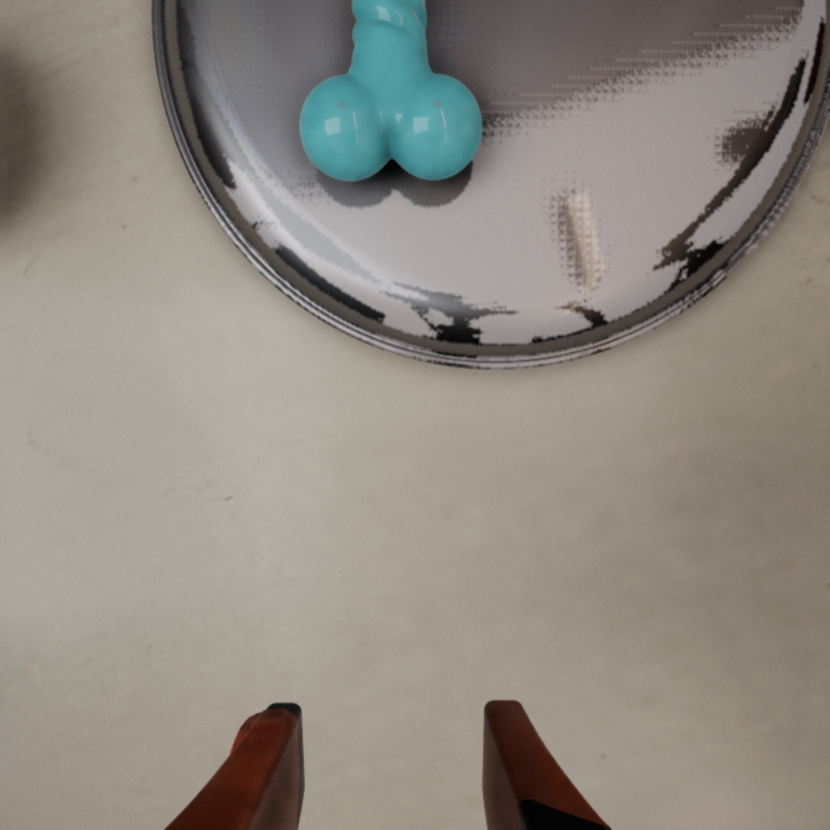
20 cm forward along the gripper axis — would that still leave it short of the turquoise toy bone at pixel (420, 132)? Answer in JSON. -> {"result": false}
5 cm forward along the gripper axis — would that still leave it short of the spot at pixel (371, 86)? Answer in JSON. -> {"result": true}
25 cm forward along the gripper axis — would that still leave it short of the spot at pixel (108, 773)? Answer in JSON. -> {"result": false}
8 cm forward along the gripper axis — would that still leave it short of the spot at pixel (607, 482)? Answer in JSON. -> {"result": true}
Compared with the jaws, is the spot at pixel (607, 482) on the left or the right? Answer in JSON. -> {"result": "right"}
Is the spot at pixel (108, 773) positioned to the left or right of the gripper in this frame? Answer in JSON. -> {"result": "left"}
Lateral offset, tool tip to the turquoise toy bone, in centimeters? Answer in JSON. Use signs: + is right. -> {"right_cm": 0.6}
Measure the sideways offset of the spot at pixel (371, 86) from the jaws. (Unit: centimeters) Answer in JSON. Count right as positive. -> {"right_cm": -0.9}
